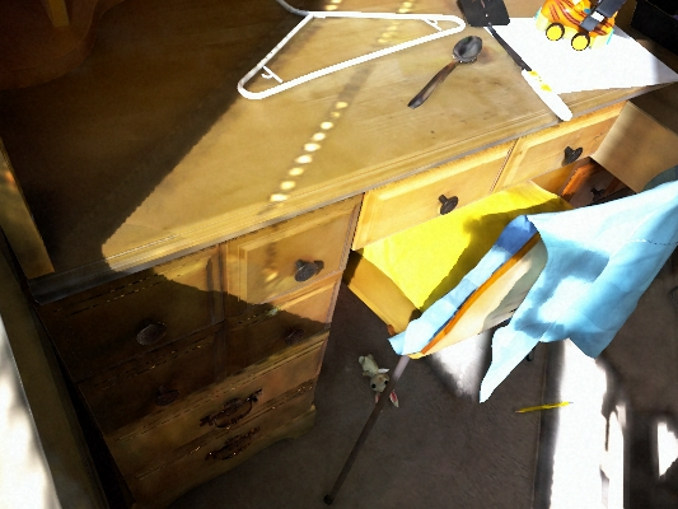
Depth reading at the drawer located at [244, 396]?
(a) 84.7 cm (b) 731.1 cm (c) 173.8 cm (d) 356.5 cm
a
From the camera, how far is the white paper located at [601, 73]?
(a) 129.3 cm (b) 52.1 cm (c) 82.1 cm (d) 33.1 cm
c
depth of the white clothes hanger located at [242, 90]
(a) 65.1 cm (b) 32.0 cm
a
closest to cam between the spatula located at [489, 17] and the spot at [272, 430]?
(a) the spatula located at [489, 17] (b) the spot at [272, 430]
a
